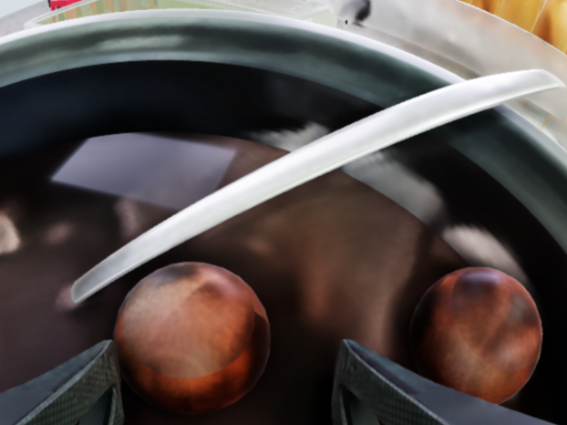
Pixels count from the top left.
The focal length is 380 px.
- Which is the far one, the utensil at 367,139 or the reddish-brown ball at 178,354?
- the utensil
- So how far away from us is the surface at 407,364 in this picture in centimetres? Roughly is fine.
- 11 cm
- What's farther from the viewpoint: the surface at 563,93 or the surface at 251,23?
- the surface at 563,93
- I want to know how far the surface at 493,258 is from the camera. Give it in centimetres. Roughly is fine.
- 13 cm
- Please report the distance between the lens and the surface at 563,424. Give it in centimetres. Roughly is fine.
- 9 cm
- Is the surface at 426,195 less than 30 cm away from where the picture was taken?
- yes
